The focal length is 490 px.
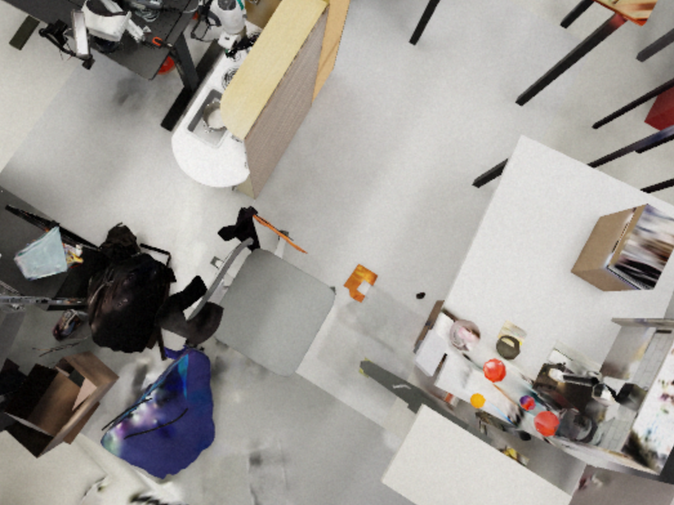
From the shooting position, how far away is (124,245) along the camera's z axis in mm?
2379

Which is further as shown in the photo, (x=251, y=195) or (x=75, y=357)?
(x=251, y=195)

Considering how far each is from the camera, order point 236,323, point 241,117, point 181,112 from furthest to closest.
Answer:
point 181,112 > point 236,323 > point 241,117

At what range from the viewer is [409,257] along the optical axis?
2.77 meters

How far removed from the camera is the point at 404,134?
284.4 centimetres

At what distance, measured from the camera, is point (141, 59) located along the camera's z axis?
1.99 metres

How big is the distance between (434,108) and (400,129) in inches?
9.42

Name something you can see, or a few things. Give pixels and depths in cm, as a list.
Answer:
- blue bag (166,436): 240.6 cm
- backpack (133,278): 216.6 cm
- office chair (294,308): 220.1 cm
- cardboard box (619,242): 203.4 cm

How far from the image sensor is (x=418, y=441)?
6.203 ft

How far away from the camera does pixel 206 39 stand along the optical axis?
2.76 metres

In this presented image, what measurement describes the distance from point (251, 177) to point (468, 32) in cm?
167.1

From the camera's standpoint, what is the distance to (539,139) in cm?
293.9

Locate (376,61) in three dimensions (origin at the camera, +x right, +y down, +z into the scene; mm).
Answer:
(229, -1116, 2874)

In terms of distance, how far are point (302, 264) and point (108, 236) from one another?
41.40 inches

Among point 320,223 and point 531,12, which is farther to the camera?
point 531,12

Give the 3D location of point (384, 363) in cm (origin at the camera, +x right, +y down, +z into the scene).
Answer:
(24.8, 59.2, 268.7)

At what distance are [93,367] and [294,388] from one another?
1.03m

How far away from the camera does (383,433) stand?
8.684ft
